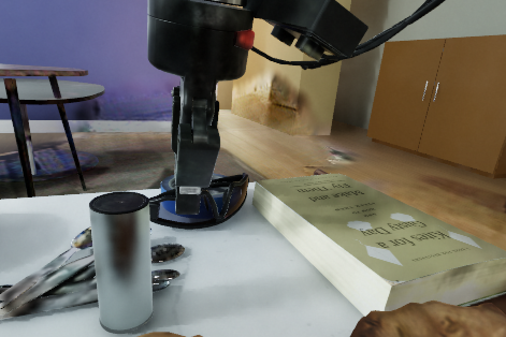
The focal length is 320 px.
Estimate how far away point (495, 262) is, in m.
0.244
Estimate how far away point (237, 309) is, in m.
0.224
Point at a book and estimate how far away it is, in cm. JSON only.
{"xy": [369, 255], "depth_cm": 23.6}
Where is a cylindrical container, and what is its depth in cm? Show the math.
Pixel: (129, 250)
Endpoints: (118, 192), (125, 333)
Size in pixels = sqrt((125 - 118)**2 + (333 - 192)**2) = 141 px
Actual size ~ 8.6 cm
Distance from the camera = focal length * actual size / size in pixels = 320 * 8.6 / 141 = 19.5 cm
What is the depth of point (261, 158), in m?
2.238
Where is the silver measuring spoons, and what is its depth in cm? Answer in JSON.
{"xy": [19, 301], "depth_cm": 20.5}
